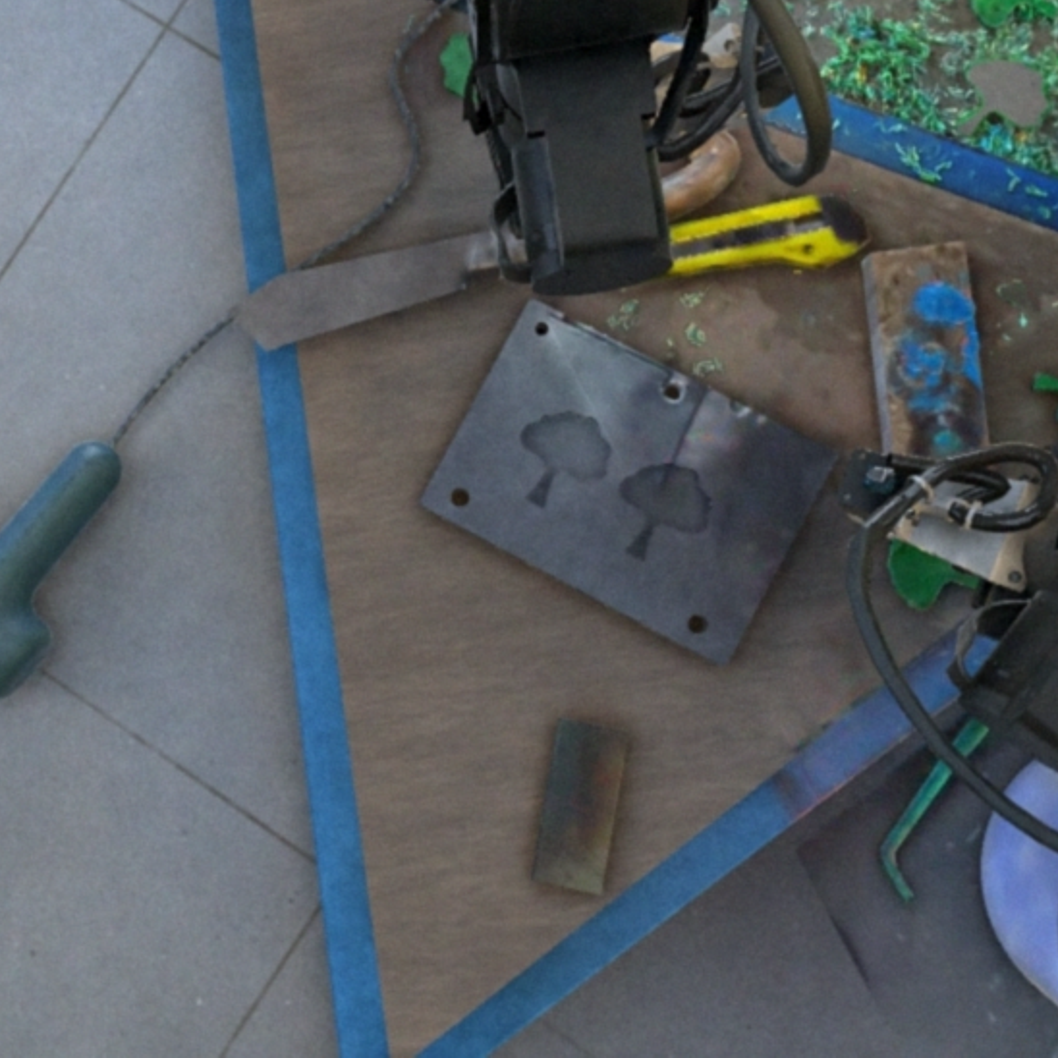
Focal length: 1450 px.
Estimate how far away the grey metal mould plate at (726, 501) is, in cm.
83.6
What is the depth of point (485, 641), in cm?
86.2
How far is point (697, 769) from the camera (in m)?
0.843
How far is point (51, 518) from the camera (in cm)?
90.0
